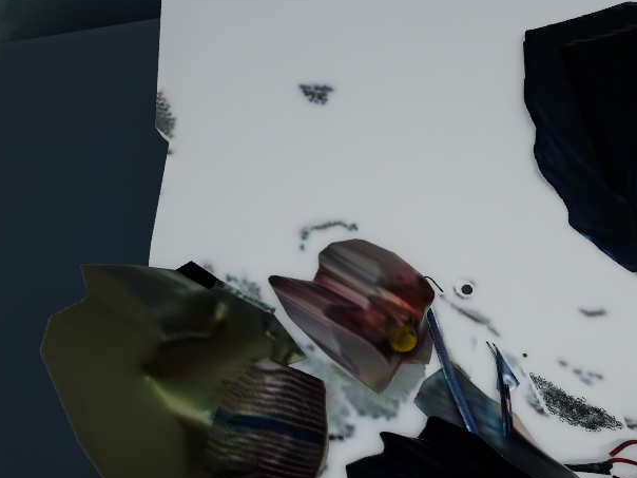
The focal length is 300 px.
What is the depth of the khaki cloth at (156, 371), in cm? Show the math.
Physical size ≈ 39.4 cm
Endpoints: (97, 469), (207, 289)
Apparent size = √((207 − 97)² + (469 − 289)²) = 211 px
Distance from the camera = focal length × physical size / apparent size = 300 × 39.4 / 211 = 56.0 cm
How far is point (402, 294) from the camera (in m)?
0.587
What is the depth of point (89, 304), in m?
0.685
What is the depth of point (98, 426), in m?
0.581
